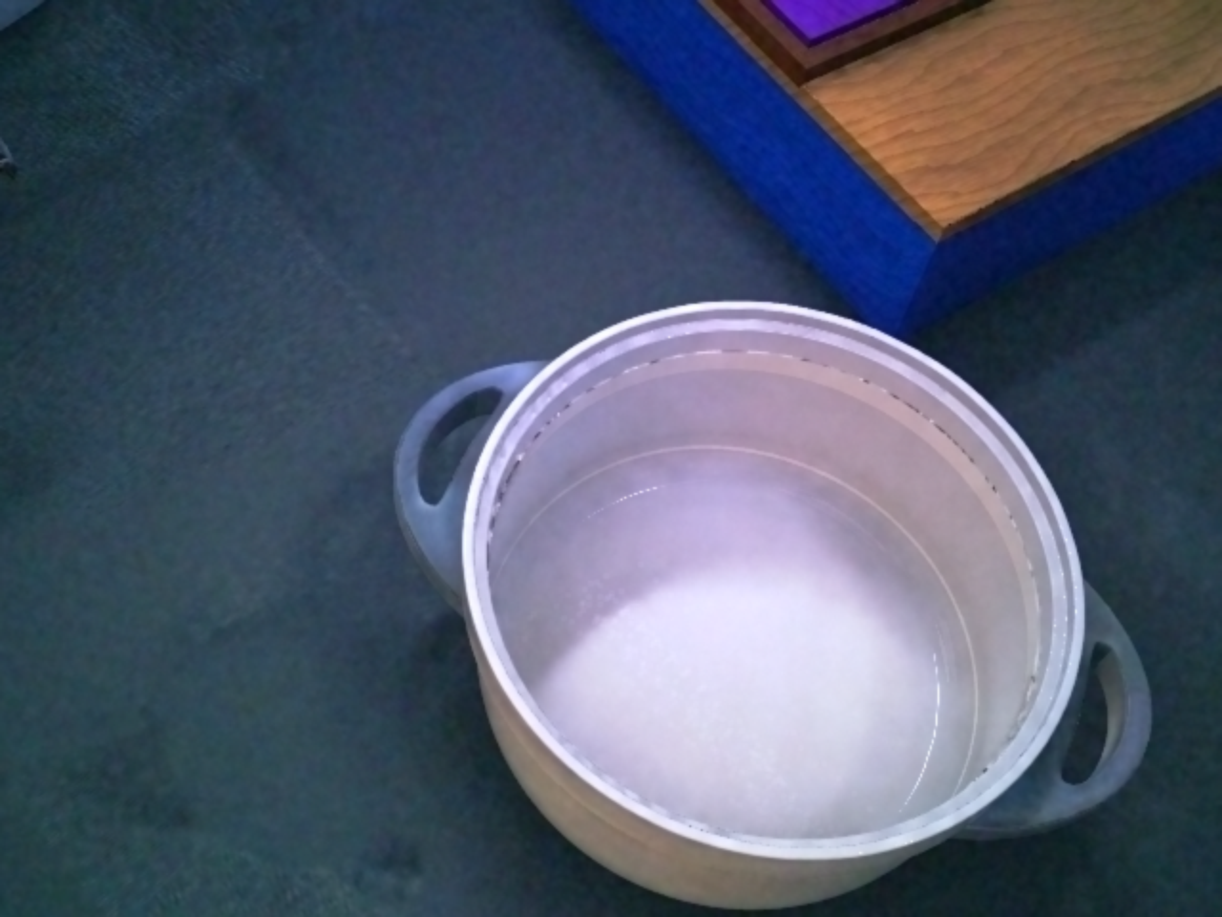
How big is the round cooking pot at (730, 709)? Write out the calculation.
True size ~ 11.8 cm
Edges: (490, 726), (1046, 474)
Size in pixels = sqrt((1046 - 490)**2 + (726 - 474)**2) = 610 px
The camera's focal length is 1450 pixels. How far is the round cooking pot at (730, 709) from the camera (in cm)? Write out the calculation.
Distance from the camera = focal length * true size / size in pixels = 1450 * 11.8 / 610 = 28.0 cm
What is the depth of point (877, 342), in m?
0.29
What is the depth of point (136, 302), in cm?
35.1
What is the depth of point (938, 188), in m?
0.34
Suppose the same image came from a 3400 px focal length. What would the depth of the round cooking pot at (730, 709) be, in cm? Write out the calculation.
Distance from the camera = focal length * true size / size in pixels = 3400 * 11.8 / 610 = 65.8 cm
